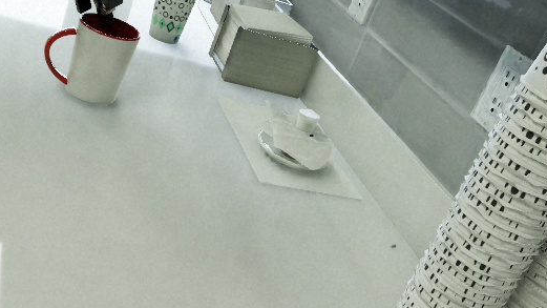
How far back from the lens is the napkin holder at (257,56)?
~129 centimetres.
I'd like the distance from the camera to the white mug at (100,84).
~99 centimetres.
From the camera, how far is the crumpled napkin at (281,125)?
~104 centimetres.
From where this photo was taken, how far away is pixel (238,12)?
~133 centimetres.
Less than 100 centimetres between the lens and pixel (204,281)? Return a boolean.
True
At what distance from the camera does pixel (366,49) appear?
~119 centimetres.
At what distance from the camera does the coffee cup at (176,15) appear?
~134 centimetres.
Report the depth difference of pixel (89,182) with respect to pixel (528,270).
~20 centimetres.
